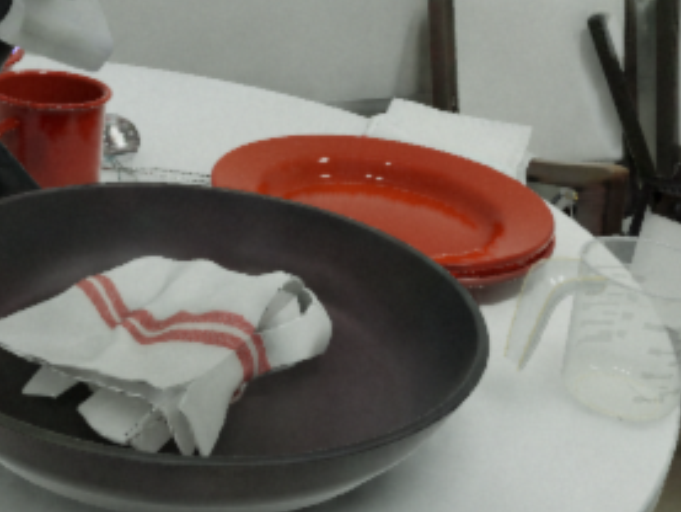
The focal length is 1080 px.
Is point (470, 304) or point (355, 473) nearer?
point (355, 473)

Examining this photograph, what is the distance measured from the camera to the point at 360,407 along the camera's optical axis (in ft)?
1.931

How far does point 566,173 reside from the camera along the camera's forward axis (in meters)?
1.486

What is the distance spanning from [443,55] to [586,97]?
0.348 meters

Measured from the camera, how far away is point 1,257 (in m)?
0.636

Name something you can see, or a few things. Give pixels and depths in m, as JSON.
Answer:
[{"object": "white red striped towel", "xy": [175, 372], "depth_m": 0.531}, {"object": "clear measuring cup", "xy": [623, 326], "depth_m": 0.594}]

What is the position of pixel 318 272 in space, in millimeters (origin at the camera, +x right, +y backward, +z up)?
(-14, -694, -10)

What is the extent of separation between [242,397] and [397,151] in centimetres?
39.3

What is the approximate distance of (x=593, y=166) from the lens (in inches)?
57.12

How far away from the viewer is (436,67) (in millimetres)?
1722

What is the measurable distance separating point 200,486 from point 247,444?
0.100 m

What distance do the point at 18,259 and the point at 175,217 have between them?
4.26 inches

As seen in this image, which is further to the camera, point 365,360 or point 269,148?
point 269,148

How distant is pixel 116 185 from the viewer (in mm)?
690

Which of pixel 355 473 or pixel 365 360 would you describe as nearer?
pixel 355 473

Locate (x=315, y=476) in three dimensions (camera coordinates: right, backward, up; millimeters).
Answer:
(-10, -457, -93)

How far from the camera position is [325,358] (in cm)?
63.3

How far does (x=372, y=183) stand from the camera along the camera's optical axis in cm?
90.2
